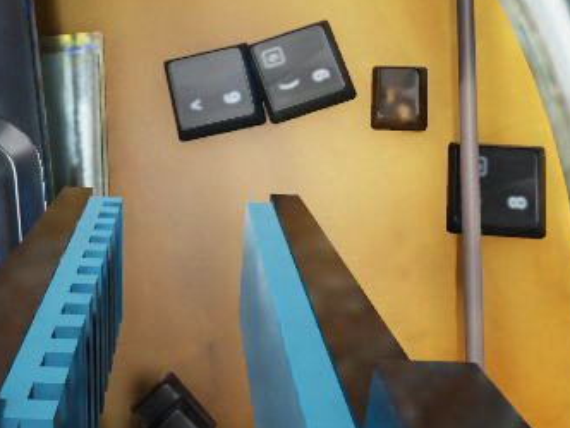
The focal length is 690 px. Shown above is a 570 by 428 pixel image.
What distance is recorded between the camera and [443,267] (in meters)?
0.14

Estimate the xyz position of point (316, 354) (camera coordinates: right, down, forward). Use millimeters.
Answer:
(2, 10, 50)

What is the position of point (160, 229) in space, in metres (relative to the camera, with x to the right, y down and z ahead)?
(-0.025, 0.003, 0.135)

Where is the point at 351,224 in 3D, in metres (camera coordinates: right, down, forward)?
(0.012, 0.002, 0.137)

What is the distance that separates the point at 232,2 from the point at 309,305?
0.346 ft

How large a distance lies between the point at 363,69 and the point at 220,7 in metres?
0.03

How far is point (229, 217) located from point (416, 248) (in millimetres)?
36

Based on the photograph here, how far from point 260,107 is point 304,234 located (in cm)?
7.2

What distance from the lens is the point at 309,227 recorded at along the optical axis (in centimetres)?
7.6

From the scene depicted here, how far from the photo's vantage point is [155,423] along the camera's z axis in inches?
4.73

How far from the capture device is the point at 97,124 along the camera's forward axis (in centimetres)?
13.6

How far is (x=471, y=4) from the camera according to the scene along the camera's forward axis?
14.2 centimetres

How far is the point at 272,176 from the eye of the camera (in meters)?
0.14

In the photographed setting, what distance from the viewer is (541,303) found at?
5.32 inches

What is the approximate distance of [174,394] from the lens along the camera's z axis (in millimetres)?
123

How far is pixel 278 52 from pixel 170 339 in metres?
0.06

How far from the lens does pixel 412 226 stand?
13.8cm
